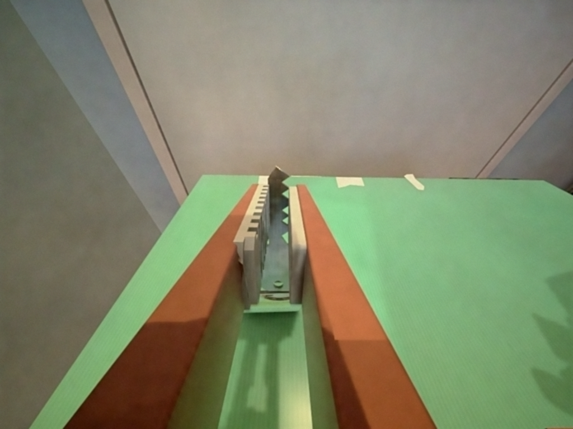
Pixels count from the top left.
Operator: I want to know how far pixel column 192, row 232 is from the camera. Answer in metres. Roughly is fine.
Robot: 0.25
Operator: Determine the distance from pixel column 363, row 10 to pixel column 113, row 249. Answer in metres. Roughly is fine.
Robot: 0.79
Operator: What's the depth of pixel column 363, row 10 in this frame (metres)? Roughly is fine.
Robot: 0.35
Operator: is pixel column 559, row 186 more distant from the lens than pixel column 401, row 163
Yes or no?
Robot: Yes.
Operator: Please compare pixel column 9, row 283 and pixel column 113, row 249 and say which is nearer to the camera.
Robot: pixel column 9, row 283
